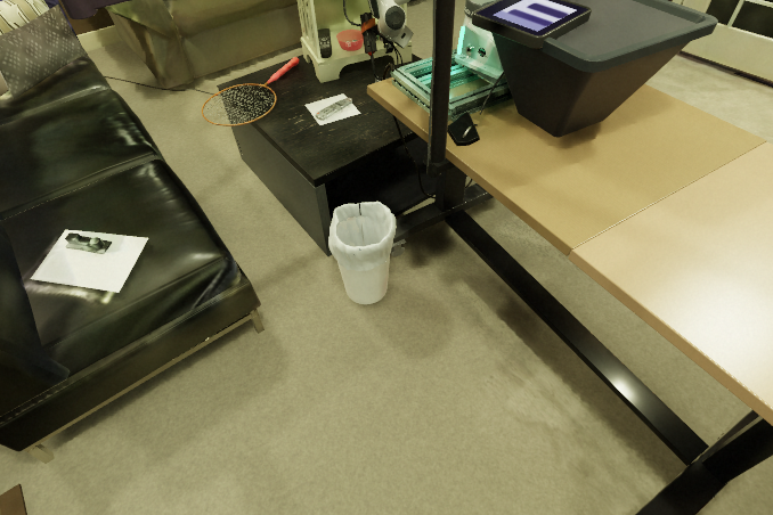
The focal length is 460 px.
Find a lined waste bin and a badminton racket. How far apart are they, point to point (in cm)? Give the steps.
Lined waste bin: pixel (354, 250), depth ≈ 136.3 cm
Badminton racket: pixel (290, 65), depth ≈ 199.2 cm
Offset in the image plane ≈ 84.1 cm
Depth offset = 199.2 - 136.3 = 62.9 cm
Straight-line distance = √(offset in the image plane² + depth offset²) = √(84.1² + 62.9²) = 105.0 cm
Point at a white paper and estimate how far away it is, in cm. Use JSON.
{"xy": [344, 114], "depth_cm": 175.7}
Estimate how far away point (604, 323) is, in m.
1.55
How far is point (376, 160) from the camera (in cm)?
214.7
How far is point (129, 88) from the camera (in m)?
2.76
